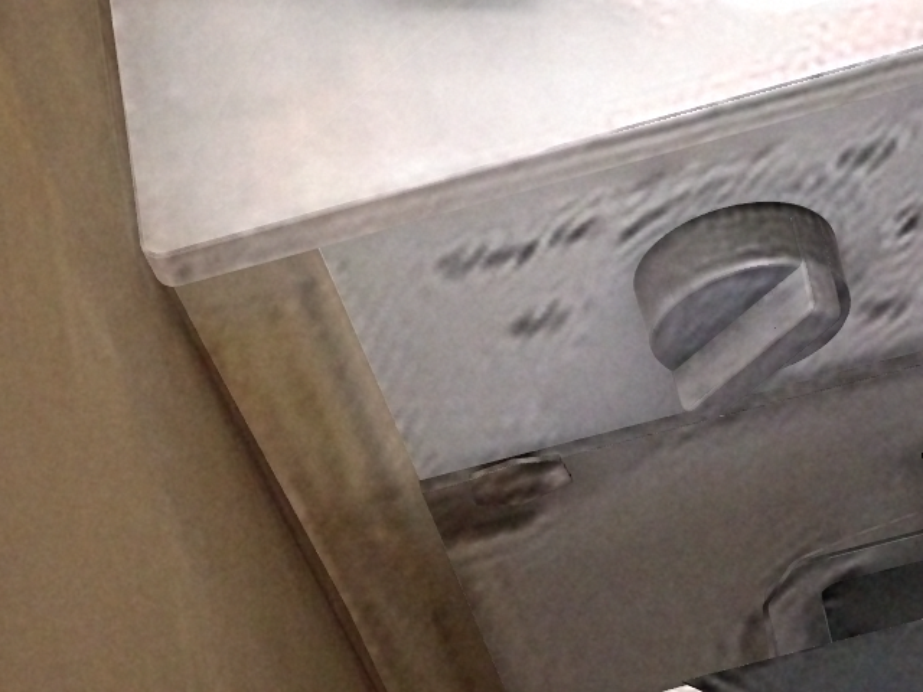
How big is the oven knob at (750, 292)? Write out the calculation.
Actual size ≈ 3.9 cm
Edge pixels: (650, 347), (837, 246)
Size in the image = √((837 − 650)² + (347 − 246)²) = 213 px
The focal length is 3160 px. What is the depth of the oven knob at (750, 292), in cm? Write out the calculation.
Depth = focal length × actual size / size in the image = 3160 × 3.9 / 213 = 57.9 cm
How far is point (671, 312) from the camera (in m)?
0.571
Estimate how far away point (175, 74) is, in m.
0.558
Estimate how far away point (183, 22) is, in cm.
56.4
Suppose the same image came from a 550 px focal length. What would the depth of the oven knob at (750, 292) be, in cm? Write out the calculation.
Depth = focal length × actual size / size in the image = 550 × 3.9 / 213 = 10.1 cm
